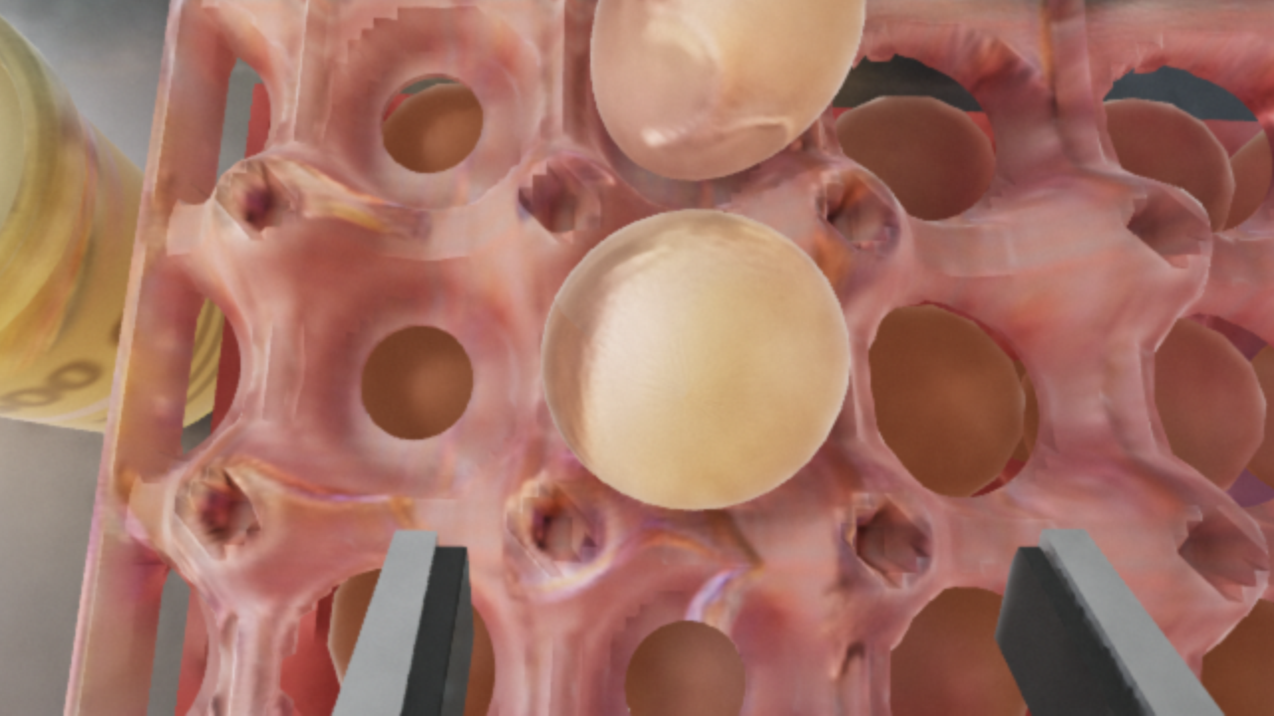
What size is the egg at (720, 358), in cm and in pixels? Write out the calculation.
True size: about 4.1 cm
Opposite edges: (540, 358), (850, 358)
Size in pixels = 850 - 540 = 310 px
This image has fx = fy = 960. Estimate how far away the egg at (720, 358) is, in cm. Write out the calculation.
Distance = focal length * true size / size in pixels = 960 * 4.1 / 310 = 12.7 cm
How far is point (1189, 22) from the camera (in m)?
0.175
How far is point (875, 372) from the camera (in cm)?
18.2
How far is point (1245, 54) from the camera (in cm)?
17.7
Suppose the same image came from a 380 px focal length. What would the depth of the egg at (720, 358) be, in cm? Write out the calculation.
Distance = focal length * true size / size in pixels = 380 * 4.1 / 310 = 5.0 cm
